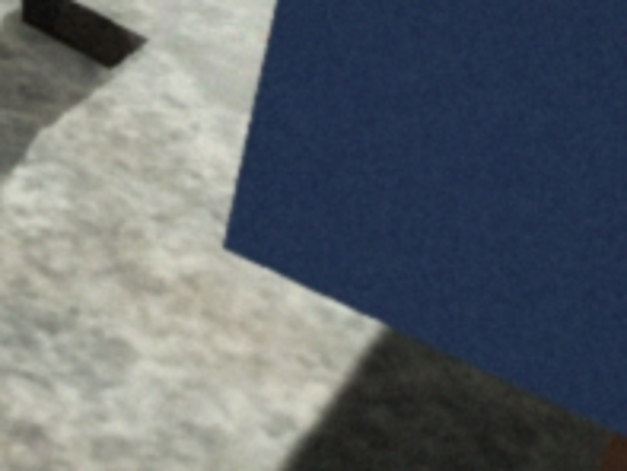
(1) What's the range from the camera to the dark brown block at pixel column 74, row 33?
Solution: 83.6 cm
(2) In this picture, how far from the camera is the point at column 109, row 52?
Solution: 83.4 cm
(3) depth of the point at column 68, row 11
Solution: 84.7 cm
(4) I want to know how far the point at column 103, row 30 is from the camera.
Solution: 84.5 cm
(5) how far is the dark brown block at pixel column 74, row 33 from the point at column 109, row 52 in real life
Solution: 2.0 cm
